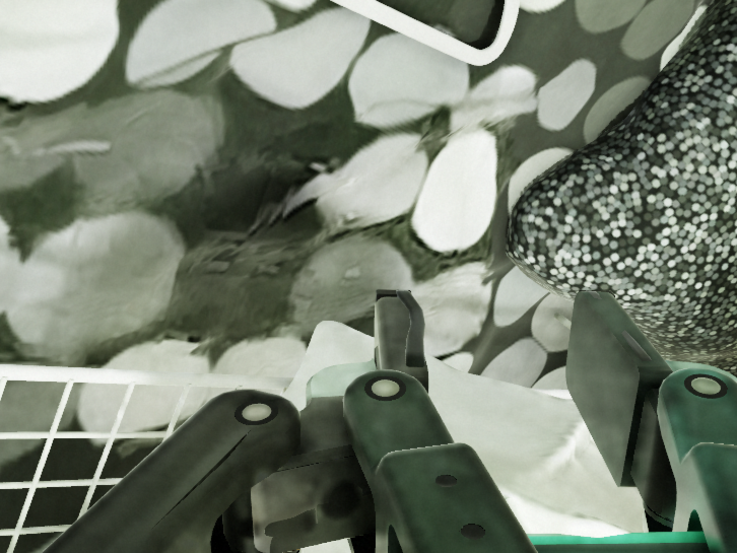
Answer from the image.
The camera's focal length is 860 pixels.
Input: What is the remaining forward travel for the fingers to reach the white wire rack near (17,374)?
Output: Only counting the approach direction, the white wire rack is forward of the fingertip plane by 152 mm.
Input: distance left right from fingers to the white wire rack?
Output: In the left-right direction, the white wire rack is displaced from the claw by 157 mm to the left.
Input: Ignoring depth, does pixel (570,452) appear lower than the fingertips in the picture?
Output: Yes.
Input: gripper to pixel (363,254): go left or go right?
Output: To reach pixel (363,254), the hand has to go left.
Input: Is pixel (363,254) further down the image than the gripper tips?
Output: No.
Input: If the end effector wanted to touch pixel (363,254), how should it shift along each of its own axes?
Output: The fingertips will meet pixel (363,254) after a gripper-frame move of 12 mm to the left, 140 mm down and 416 mm forward.
